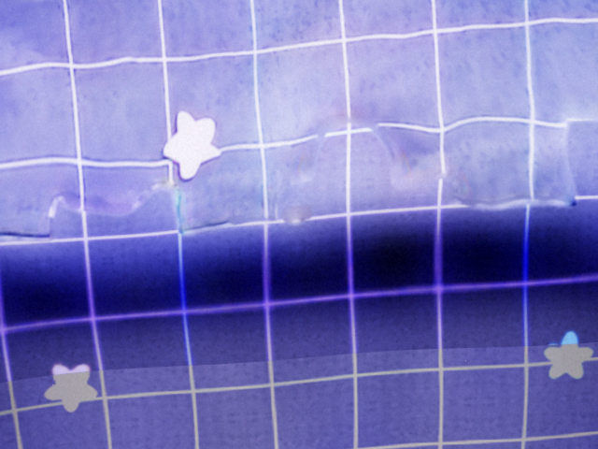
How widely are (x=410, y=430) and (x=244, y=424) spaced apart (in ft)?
0.706

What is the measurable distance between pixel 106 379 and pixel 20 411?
11.2 cm

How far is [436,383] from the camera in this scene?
5.086 feet

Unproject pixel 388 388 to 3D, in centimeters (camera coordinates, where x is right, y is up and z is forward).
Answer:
(11.3, -20.8, 155.0)

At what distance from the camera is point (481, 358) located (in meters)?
1.539

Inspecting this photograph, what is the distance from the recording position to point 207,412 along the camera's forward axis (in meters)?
1.533

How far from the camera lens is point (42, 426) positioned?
1.515 metres

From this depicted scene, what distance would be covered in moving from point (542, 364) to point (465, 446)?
5.85 inches

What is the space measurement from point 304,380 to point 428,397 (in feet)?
0.533

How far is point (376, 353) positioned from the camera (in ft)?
5.026

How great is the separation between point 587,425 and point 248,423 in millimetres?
438

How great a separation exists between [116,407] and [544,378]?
54.1 centimetres

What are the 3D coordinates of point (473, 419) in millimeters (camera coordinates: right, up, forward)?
(224, -250, 1567)

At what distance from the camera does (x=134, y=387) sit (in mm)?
1517

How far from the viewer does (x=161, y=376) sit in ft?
4.967

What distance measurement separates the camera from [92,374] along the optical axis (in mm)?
1506

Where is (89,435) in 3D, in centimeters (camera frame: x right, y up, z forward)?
(-26.3, -26.4, 153.2)

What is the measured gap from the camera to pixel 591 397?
1.564 metres
